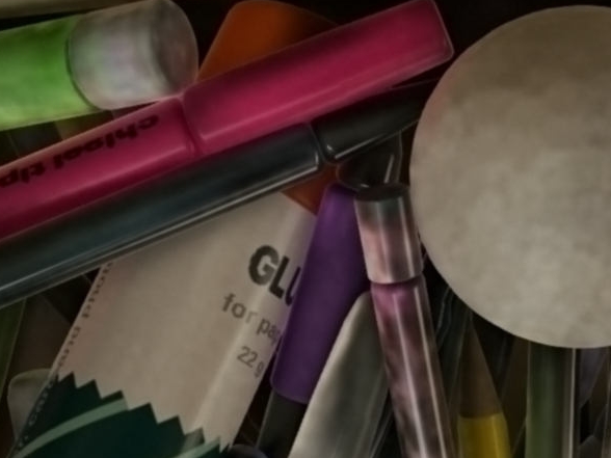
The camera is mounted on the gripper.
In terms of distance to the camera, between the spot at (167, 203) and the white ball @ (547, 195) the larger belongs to the spot at (167, 203).
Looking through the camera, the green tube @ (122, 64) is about 185mm away.
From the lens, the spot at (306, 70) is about 182mm away.
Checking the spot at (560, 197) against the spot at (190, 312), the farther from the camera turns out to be the spot at (190, 312).
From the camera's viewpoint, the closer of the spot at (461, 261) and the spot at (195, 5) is the spot at (461, 261).
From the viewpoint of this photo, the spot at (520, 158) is 158mm away.
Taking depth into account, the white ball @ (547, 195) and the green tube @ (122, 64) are 60mm apart.
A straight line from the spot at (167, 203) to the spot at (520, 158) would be 49mm long.
